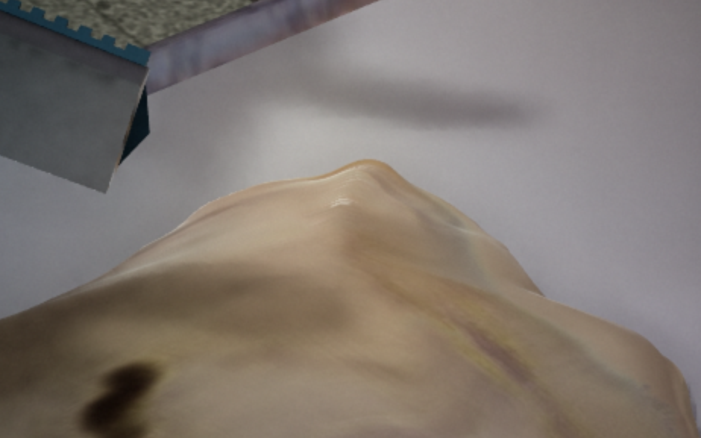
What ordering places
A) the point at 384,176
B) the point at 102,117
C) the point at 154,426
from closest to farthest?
the point at 102,117 → the point at 154,426 → the point at 384,176

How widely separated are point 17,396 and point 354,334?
5.9 cm

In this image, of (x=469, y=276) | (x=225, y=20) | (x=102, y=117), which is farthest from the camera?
(x=225, y=20)

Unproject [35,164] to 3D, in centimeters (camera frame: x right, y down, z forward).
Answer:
(-5.1, -0.9, 35.6)

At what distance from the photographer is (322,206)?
410 mm

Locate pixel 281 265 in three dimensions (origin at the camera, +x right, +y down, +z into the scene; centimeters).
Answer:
(-1.2, 0.8, 38.7)

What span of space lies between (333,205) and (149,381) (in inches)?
2.15

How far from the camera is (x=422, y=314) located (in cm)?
38.8

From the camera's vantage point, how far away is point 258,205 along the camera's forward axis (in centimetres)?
42.2

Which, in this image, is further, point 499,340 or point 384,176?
point 384,176

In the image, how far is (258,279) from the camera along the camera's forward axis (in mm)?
385

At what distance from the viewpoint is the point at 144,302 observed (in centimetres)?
38.4

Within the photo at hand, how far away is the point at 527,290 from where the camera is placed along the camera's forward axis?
41.3 cm

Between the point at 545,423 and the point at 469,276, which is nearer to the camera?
the point at 545,423

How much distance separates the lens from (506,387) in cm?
38.4

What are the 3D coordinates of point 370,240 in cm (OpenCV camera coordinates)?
(0.4, 0.4, 39.5)

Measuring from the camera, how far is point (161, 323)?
38.1 centimetres

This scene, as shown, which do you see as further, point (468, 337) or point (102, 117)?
point (468, 337)

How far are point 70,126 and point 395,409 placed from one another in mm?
74

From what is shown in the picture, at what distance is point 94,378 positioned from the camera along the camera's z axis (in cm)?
37.7

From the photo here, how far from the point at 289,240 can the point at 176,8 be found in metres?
1.610
